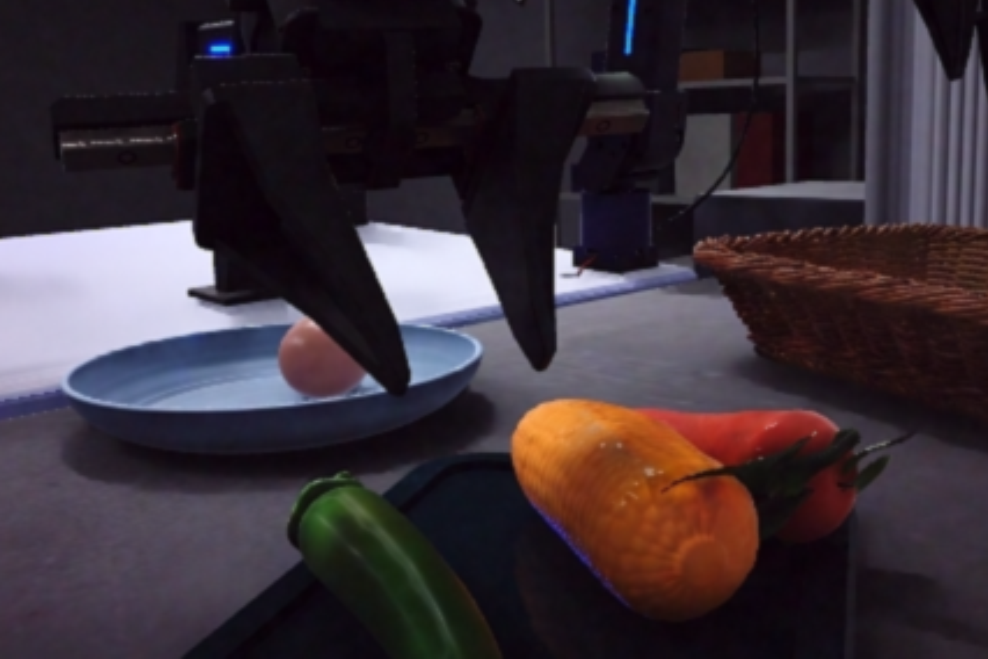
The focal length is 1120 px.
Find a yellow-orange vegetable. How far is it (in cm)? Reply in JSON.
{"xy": [590, 483], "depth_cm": 30.6}
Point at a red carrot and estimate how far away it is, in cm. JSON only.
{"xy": [817, 469], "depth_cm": 32.0}
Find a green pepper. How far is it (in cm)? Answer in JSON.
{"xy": [367, 546], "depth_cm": 29.2}
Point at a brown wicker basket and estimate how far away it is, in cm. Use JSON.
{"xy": [938, 330], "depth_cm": 48.5}
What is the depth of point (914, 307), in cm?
48.3
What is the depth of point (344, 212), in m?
0.283
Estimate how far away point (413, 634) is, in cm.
25.6
